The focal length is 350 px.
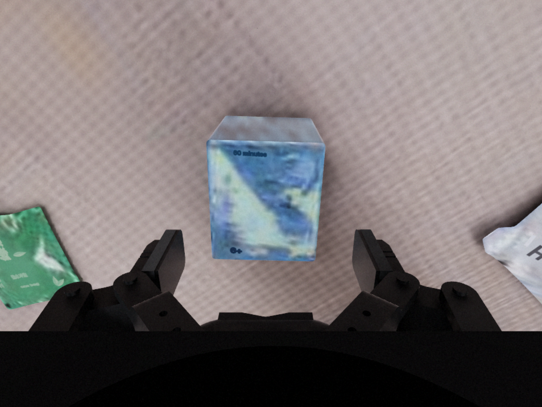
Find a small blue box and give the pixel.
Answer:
(275,197)

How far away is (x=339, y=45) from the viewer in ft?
0.829

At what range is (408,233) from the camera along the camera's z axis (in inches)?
12.44

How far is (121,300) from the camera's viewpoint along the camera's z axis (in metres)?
0.121

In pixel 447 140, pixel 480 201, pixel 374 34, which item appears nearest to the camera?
pixel 374 34

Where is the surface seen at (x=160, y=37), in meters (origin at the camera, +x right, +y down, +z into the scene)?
(-0.080, -0.121, 0.252)

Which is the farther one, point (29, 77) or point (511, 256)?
point (511, 256)

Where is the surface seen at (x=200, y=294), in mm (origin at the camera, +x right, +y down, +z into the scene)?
(-70, 90, 346)

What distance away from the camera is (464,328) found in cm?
10.6

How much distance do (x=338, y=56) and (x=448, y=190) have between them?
14.9 cm

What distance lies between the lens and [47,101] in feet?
0.889

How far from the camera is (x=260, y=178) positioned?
0.676ft

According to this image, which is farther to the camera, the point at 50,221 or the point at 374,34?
the point at 50,221

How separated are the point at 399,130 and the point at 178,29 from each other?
18.5 centimetres

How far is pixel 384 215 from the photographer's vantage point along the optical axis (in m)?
0.309

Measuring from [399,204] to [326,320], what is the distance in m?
0.143

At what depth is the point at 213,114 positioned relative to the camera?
274 mm

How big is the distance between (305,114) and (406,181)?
0.105m
